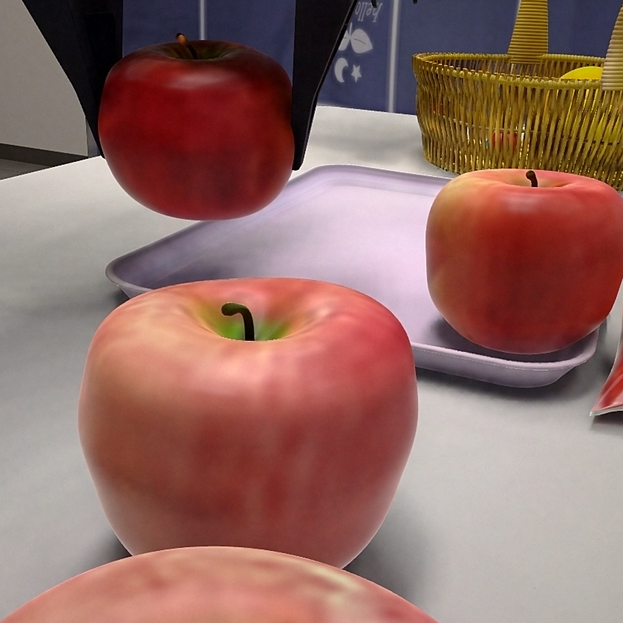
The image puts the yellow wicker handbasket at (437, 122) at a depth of 0.655 m.
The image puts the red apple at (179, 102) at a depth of 0.295 m.
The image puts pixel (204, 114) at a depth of 0.297 m.
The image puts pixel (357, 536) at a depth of 0.170 m.
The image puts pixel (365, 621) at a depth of 0.095 m.
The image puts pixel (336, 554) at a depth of 0.167 m.
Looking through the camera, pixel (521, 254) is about 0.277 m away.
